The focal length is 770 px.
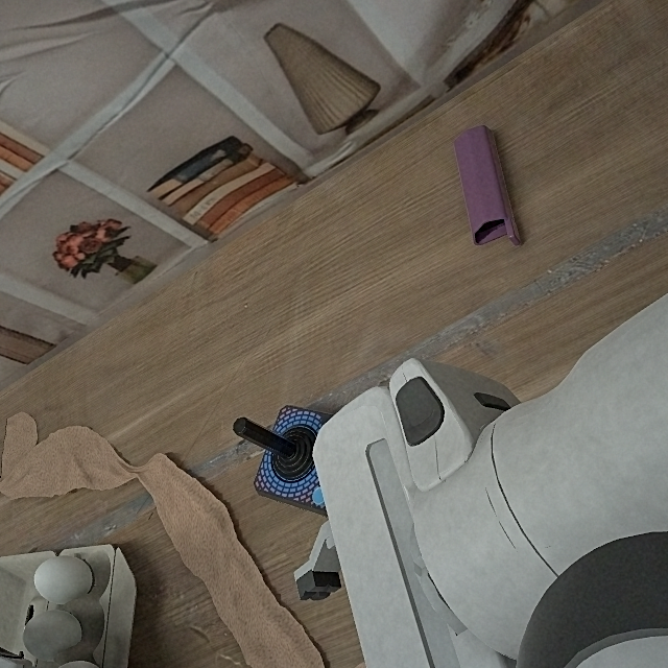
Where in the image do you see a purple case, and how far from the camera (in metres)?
[492, 213], 0.650 metres

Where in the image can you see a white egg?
[64, 586]

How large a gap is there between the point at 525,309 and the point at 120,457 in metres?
0.46

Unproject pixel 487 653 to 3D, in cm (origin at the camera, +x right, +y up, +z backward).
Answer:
(5.9, -12.2, -29.2)

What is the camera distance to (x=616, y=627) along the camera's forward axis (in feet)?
0.51

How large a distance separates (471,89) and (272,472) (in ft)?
1.39

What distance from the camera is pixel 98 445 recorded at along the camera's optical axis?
85.2 cm

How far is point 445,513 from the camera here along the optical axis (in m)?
0.29

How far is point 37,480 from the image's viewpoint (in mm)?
880

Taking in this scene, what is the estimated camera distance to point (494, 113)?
0.73 metres

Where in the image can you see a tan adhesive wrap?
[242,603]

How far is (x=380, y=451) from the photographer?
367mm

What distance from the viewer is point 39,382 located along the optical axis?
0.97m

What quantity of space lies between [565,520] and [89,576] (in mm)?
595

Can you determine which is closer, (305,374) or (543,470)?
(543,470)

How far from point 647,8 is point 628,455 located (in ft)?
1.91

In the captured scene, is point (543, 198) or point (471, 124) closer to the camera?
point (543, 198)

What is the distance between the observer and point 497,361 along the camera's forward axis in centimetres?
62.1

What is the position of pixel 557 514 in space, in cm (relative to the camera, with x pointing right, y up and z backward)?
(7.5, -6.1, -25.8)
